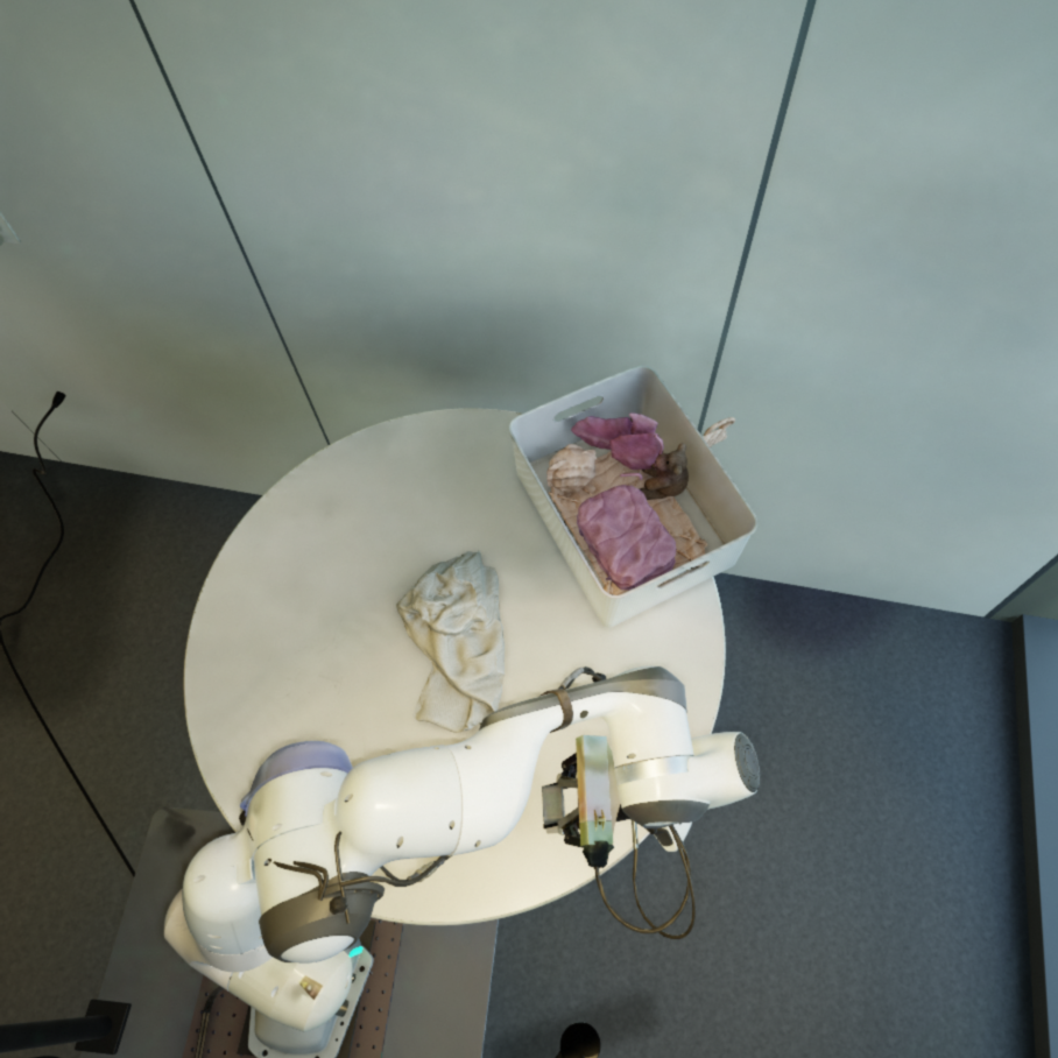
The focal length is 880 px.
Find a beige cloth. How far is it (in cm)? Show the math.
Pixel: (465, 614)
Edge pixels: (442, 561), (468, 730)
Apparent size = sqrt((468 - 442)^2 + (730 - 561)^2) = 171 px
Real size ≈ 30.0 cm
Depth = focal length * real size / apparent size = 880 * 30.0 / 171 = 154.4 cm
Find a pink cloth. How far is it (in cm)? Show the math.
Pixel: (646, 552)
Edge pixels: (594, 555), (659, 517)
Apparent size = sqrt((659 - 594)^2 + (555 - 517)^2) = 75 px
Real size ≈ 13.1 cm
Depth = focal length * real size / apparent size = 880 * 13.1 / 75 = 153.7 cm
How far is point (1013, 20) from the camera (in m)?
1.136
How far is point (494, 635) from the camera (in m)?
1.500
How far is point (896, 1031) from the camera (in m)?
2.218
